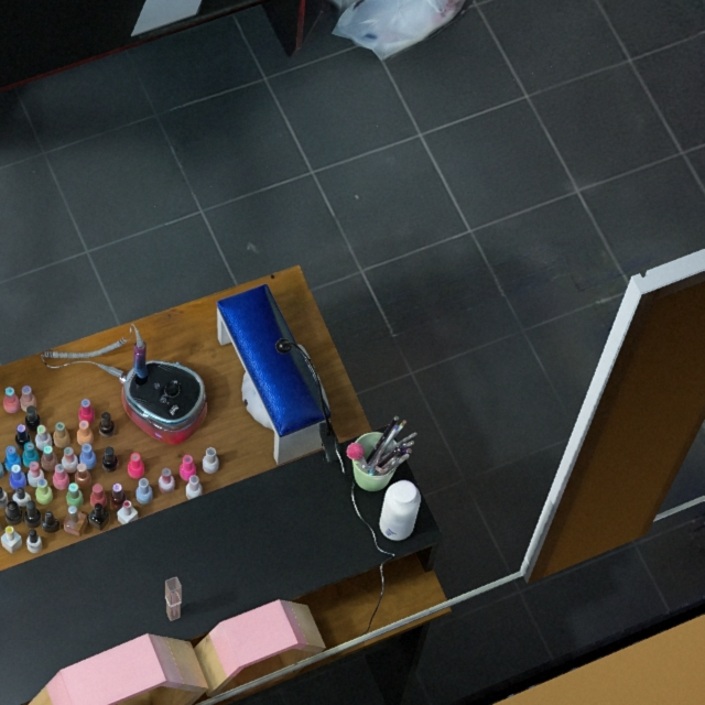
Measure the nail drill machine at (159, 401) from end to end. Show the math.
Real size: about 15.9 cm
Edge pixels: (137, 425), (191, 370)
Apparent size = sqrt((191 - 137)^2 + (425 - 370)^2) = 77 px
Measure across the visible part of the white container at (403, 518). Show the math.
Real size: about 6.5 cm
Edge pixels: (382, 508), (416, 516)
Apparent size = sqrt((416 - 382)^2 + (516 - 508)^2) = 35 px
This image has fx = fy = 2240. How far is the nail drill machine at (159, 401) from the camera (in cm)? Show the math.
Depth = focal length * real size / apparent size = 2240 * 15.9 / 77 = 462.5 cm
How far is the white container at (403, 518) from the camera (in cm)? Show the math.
Depth = focal length * real size / apparent size = 2240 * 6.5 / 35 = 416.0 cm
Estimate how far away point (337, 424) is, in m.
4.565
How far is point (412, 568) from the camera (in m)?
4.438
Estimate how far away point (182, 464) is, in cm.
446.8
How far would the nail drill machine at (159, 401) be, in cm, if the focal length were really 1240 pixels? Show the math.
Depth = focal length * real size / apparent size = 1240 * 15.9 / 77 = 256.1 cm
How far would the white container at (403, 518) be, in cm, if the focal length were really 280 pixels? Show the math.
Depth = focal length * real size / apparent size = 280 * 6.5 / 35 = 52.0 cm
